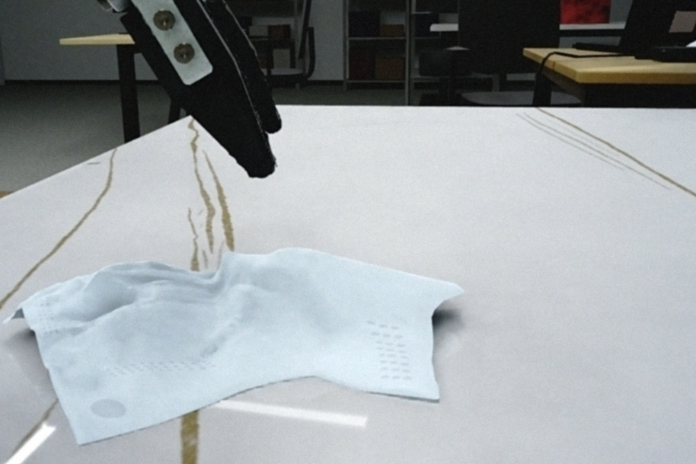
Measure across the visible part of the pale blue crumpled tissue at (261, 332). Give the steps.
True size: about 13.8 cm
Edge pixels: (42, 360), (434, 311)
Size in the image = sqrt((434 - 42)^2 + (360 - 311)^2) = 395 px
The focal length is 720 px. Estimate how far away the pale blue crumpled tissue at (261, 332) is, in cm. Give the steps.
Depth = focal length * true size / size in the image = 720 * 13.8 / 395 = 25.2 cm
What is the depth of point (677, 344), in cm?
26.1
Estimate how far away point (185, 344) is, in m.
0.251
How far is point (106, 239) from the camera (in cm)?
39.2
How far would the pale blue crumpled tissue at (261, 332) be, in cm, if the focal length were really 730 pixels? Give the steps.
Depth = focal length * true size / size in the image = 730 * 13.8 / 395 = 25.5 cm
